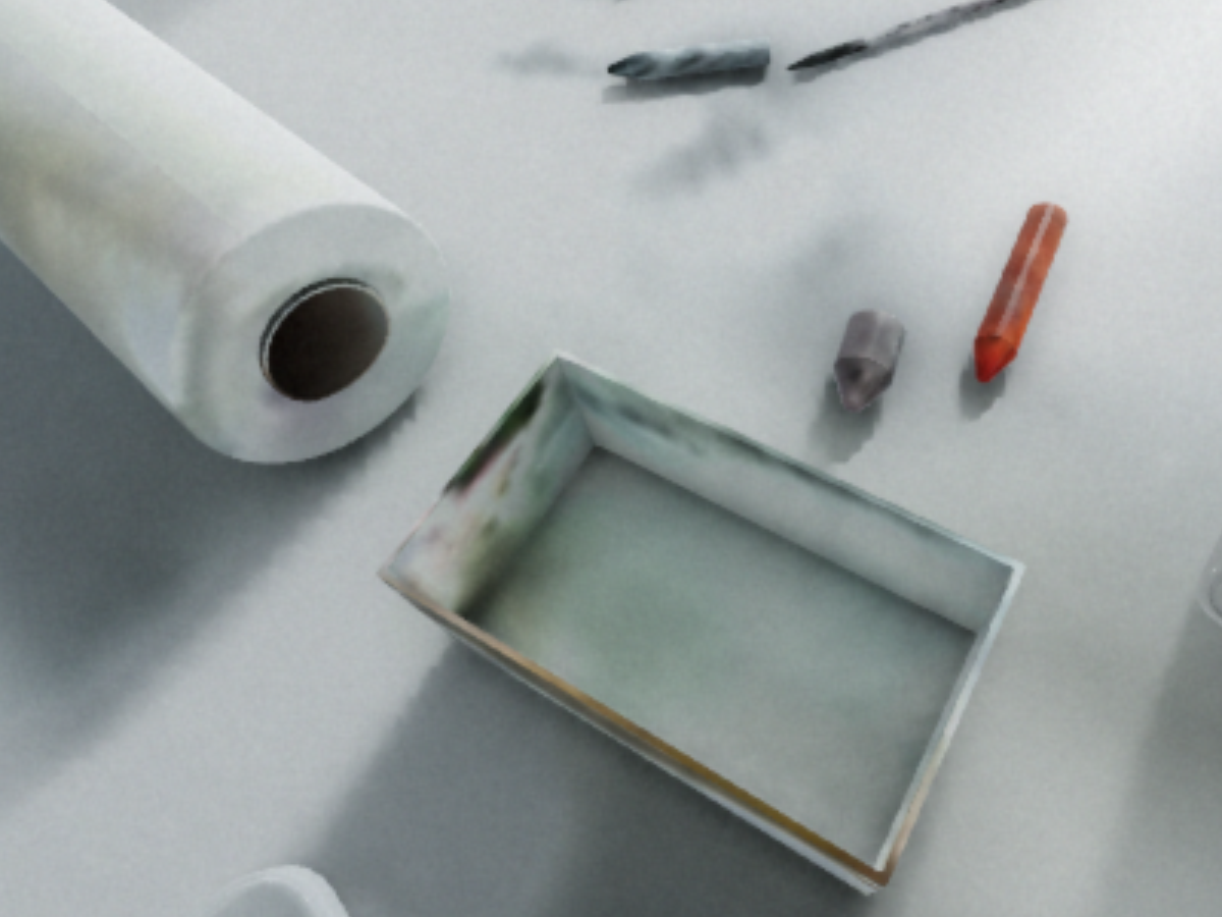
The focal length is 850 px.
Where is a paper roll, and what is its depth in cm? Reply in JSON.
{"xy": [279, 255], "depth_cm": 25.1}
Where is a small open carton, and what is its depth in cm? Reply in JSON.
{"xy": [685, 640], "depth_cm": 27.0}
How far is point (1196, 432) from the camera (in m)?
0.297
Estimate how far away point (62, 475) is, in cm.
32.3
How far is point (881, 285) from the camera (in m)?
0.339
